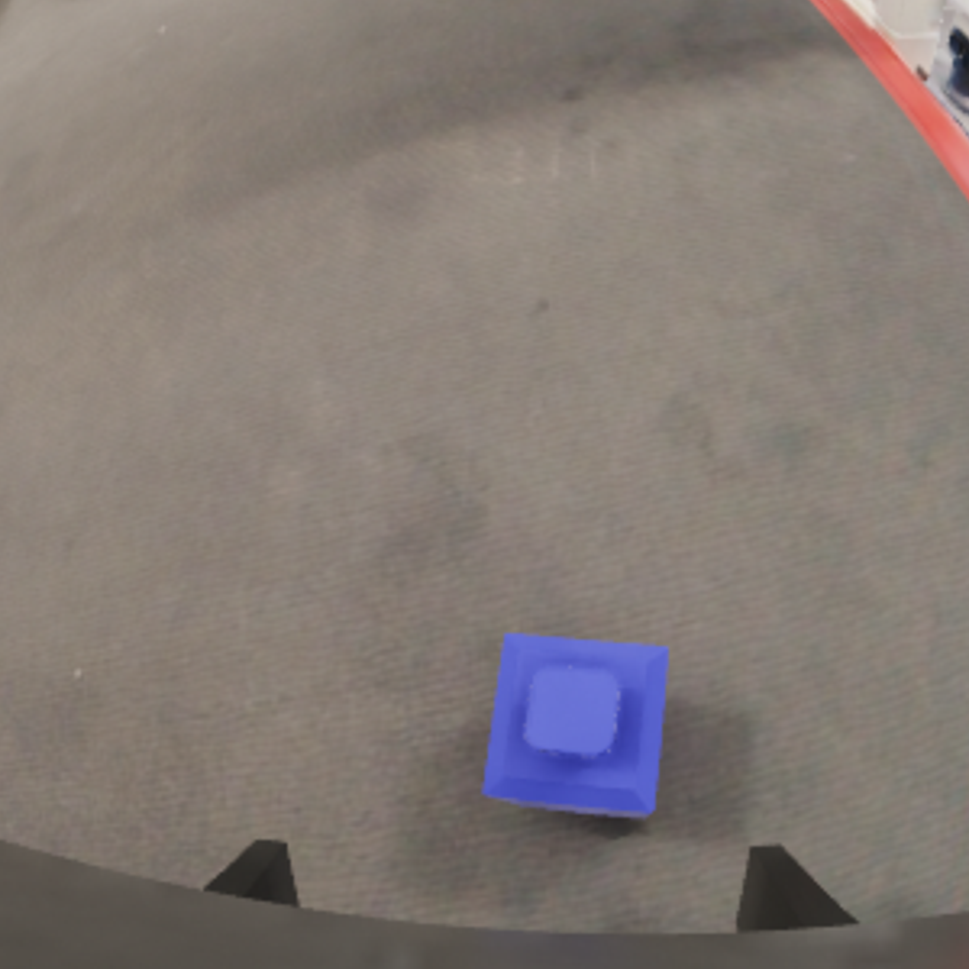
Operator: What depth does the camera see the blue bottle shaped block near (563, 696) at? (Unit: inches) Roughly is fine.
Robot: 7
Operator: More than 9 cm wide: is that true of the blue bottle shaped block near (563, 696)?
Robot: no
